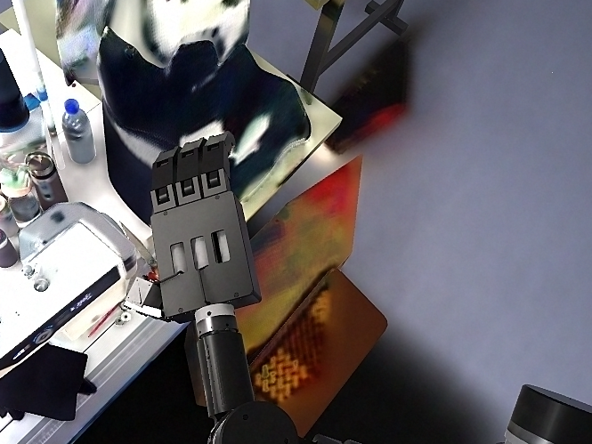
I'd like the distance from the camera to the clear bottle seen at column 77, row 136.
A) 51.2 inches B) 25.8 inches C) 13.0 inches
A
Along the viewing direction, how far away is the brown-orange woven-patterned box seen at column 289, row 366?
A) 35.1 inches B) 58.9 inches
B
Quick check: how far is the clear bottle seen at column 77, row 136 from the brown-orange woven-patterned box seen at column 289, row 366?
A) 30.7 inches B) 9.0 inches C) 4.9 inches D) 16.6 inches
A
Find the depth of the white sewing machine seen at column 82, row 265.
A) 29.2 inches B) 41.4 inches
B
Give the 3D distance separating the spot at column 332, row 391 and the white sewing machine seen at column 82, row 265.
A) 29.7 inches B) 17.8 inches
A
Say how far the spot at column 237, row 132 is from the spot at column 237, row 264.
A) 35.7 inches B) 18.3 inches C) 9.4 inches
A
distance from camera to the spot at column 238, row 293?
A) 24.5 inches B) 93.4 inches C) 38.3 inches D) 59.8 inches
A
